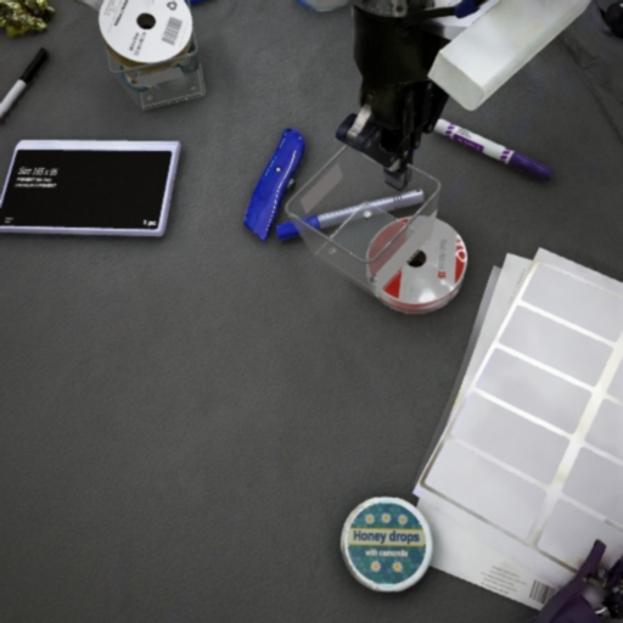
### What is the Euclidean distance between the spot at pixel 293,352 and the clear plastic container seen at 379,248? No need to be exact. Use a full sentence.
The distance separating the spot at pixel 293,352 and the clear plastic container seen at 379,248 is roughly 0.13 meters.

### How far away from the viewer does the blue box cutter seen at 256,217 sit? No need to be exact. Use a full sentence.
In this image, the depth of the blue box cutter seen at 256,217 is roughly 0.74 meters.

### Estimate depth: the clear plastic container seen at 379,248. No need to be exact. Use a full sentence.
The z-distance from the camera to the clear plastic container seen at 379,248 is 0.64 meters.

